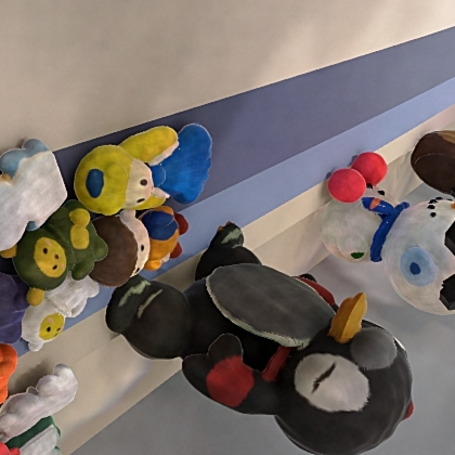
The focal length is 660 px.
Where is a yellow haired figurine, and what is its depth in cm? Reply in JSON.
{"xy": [148, 159], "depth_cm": 37.1}
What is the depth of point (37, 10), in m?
0.28
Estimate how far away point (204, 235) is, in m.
0.50
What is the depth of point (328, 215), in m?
0.69
